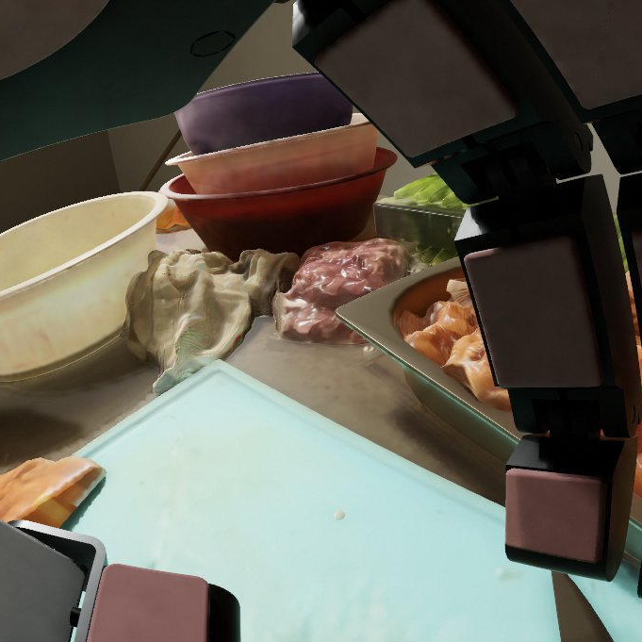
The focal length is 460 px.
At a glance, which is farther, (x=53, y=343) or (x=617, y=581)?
(x=53, y=343)

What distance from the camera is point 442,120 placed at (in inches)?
2.72

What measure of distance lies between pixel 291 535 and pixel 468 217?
0.667 ft

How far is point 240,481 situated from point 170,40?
10.44 inches

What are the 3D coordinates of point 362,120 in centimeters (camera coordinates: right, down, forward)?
(5.7, -30.6, 65.3)

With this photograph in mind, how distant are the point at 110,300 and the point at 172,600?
1.377ft

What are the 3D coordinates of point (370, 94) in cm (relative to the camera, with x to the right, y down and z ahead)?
(0.8, -3.8, 7.0)

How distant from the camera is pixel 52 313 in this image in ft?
1.274

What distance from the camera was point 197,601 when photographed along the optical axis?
0.223 feet

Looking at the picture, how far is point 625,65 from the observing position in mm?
45

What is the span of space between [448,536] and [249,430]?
0.505 feet

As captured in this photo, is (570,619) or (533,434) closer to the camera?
(533,434)

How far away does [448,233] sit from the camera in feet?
1.388

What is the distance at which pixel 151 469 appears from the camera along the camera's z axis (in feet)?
0.940

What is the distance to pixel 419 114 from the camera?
0.070 metres

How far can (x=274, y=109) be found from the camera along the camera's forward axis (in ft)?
1.518

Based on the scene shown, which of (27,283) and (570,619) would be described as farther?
(27,283)
